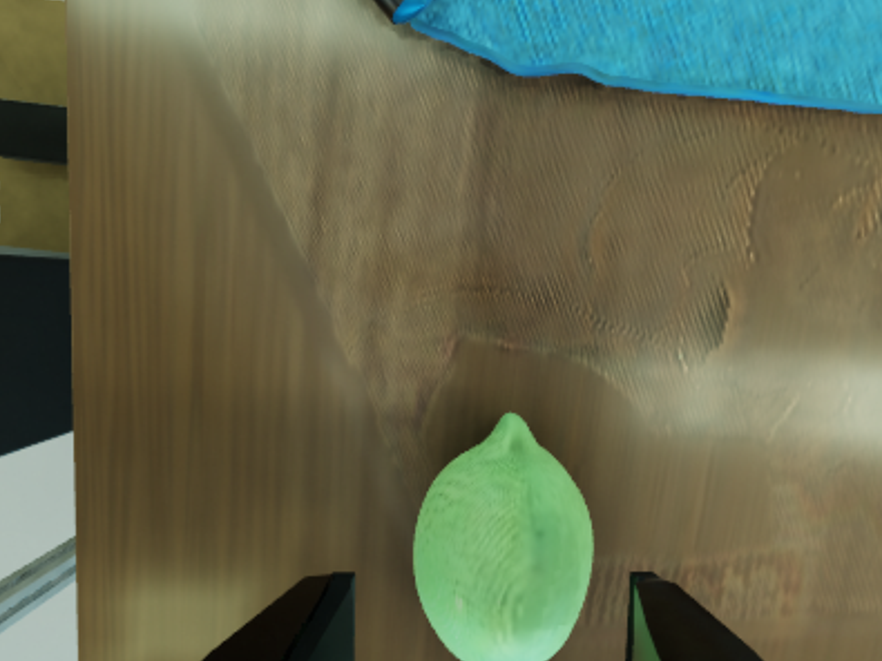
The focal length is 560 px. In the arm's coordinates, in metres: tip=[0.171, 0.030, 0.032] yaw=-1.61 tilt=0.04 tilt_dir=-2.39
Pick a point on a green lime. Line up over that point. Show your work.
Green lime: pixel (485, 579)
Where the gripper would land: (494, 609)
Offset right in the image ≈ -0.001 m
Offset up in the image ≈ 0.007 m
Image right, in the arm's axes = (cos(yaw), sin(yaw)) = (cos(-1.61), sin(-1.61)) = (-0.039, -0.999)
Image up, in the arm's axes = (-sin(yaw), cos(yaw)) = (0.999, -0.039)
Move = offset right × image right + offset up × image up = -0.001 × (-0.039, -0.999) + 0.007 × (0.999, -0.039) = (0.007, 0.001) m
Goal = tip + move = (0.171, 0.030) + (0.007, 0.001) = (0.178, 0.031) m
Length of the move = √(0.007² + 0.001²) = 0.007 m
Already lined up (within 0.02 m)? 0.007 < 0.02, so yes
